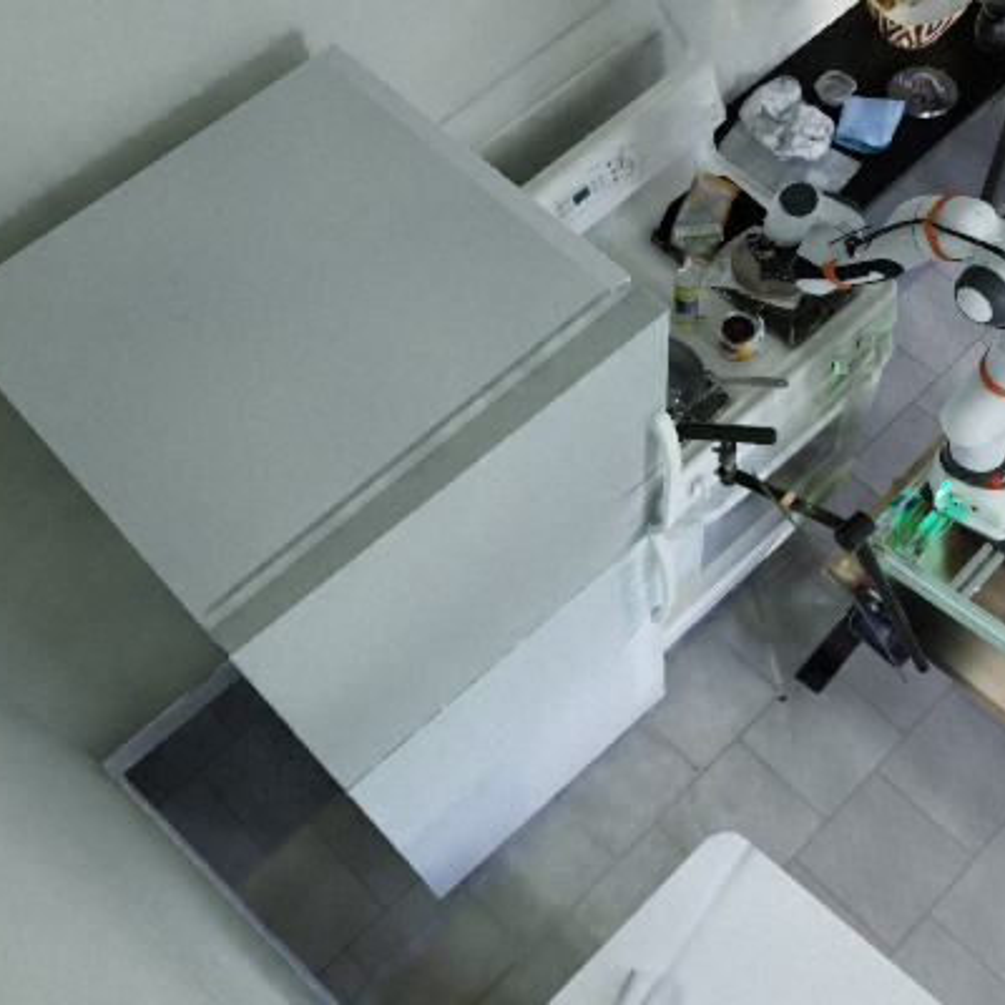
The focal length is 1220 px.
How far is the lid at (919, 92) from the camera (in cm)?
303.3
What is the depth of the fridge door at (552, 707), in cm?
249.3
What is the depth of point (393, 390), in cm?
168.4
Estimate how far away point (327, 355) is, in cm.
171.9
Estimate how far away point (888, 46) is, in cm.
322.1
